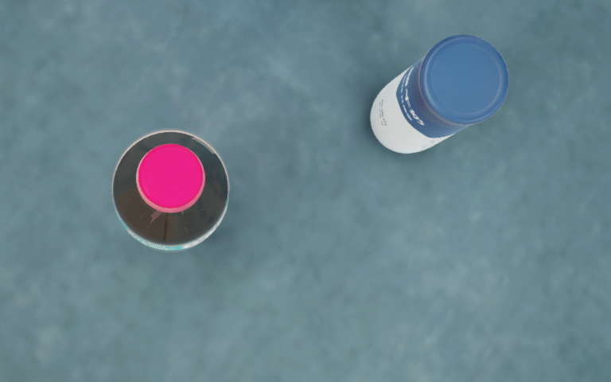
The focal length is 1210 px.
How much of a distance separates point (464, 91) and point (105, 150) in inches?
10.41

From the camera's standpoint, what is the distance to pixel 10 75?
792 millimetres

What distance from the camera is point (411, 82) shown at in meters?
0.675

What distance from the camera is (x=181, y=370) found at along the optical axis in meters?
0.792

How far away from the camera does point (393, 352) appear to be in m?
0.808

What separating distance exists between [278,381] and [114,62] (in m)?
0.237

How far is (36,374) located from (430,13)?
14.03 inches

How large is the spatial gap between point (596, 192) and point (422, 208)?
122 millimetres

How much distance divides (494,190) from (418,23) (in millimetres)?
125

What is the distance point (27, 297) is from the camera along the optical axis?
0.784 metres

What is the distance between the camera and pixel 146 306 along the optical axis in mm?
792

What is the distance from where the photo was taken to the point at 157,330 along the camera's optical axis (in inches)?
31.17

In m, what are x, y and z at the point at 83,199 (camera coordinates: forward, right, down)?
(0.792, -0.145, 0.005)

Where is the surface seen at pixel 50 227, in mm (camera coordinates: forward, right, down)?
(788, -166, 24)

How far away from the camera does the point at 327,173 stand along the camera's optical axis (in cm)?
81.1

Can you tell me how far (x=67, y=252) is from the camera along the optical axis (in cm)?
78.9

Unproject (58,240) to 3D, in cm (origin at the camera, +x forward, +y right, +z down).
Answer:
(78.8, -16.1, 3.2)

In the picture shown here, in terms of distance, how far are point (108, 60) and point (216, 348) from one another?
203mm
